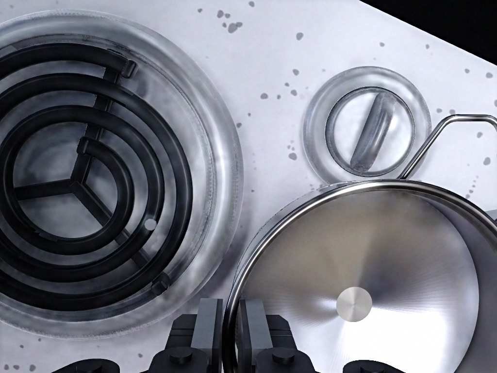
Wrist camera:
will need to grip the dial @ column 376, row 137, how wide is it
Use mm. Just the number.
35
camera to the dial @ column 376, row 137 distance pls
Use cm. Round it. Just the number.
19
